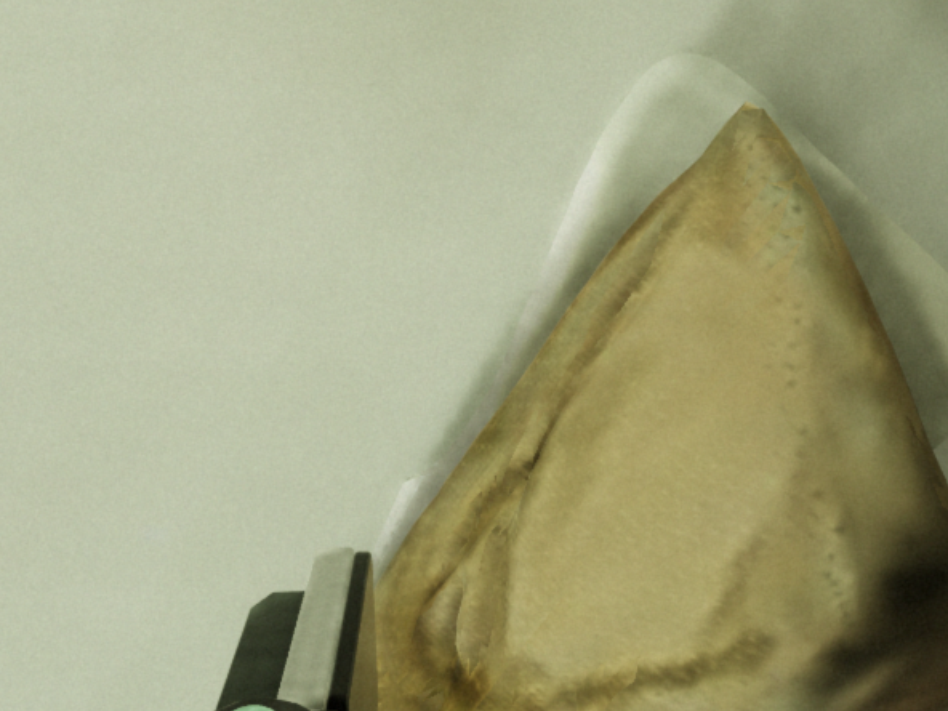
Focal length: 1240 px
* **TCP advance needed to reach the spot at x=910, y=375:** 13.1 centimetres.
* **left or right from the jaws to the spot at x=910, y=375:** Right.
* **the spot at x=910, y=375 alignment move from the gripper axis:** Right 7.7 centimetres and down 1.4 centimetres.
